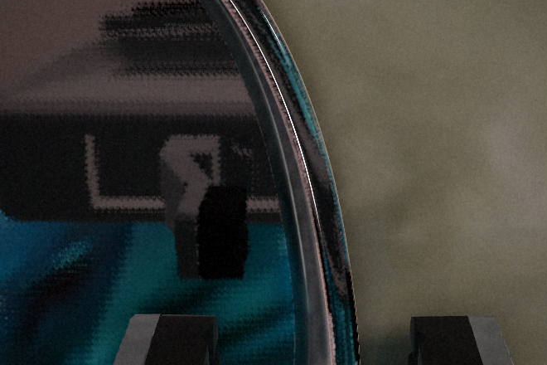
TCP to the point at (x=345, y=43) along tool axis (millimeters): 19
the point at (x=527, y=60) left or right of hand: right
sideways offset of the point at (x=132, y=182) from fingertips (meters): 0.04 left
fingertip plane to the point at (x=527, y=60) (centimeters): 2
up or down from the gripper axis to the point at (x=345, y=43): up
